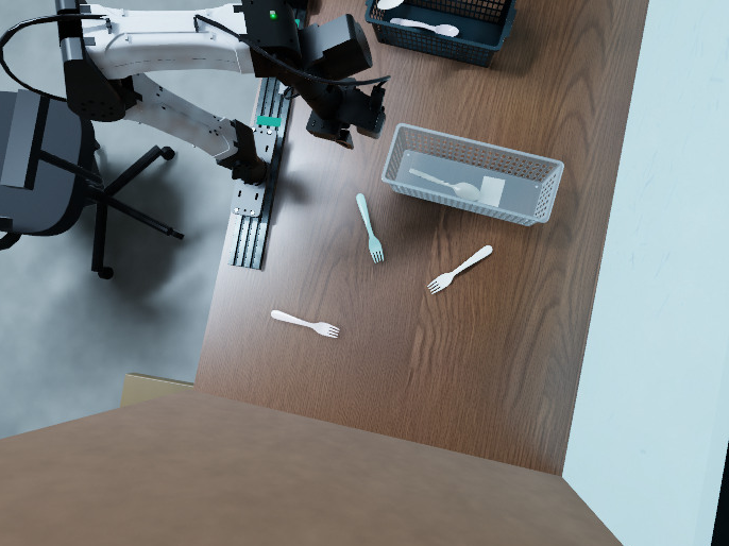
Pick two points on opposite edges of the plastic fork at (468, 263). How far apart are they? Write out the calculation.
True span ≈ 14.0 cm
Edge pixels: (438, 284), (491, 248)
Apparent span = sqrt((491 - 438)^2 + (284 - 248)^2) = 64 px
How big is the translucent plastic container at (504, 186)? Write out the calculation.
True span ≈ 34.4 cm
Edge pixels: (387, 153), (555, 196)
Apparent span = sqrt((555 - 387)^2 + (196 - 153)^2) = 173 px
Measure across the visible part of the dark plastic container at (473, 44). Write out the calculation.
True span ≈ 30.4 cm
Edge pixels: (375, 33), (509, 33)
Apparent span = 509 - 375 = 134 px
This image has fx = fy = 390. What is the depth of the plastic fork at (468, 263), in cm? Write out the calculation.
Distance from the camera = focal length * true span / apparent span = 390 * 14.0 / 64 = 85.3 cm
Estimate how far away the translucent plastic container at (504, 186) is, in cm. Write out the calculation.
Distance from the camera = focal length * true span / apparent span = 390 * 34.4 / 173 = 77.5 cm
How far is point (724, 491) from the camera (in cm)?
66.1
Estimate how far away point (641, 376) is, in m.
0.596
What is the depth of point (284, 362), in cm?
88.4
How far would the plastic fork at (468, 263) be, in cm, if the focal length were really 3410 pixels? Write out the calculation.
Distance from the camera = focal length * true span / apparent span = 3410 * 14.0 / 64 = 745.9 cm
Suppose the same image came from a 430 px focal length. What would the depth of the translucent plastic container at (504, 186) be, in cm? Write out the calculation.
Distance from the camera = focal length * true span / apparent span = 430 * 34.4 / 173 = 85.5 cm
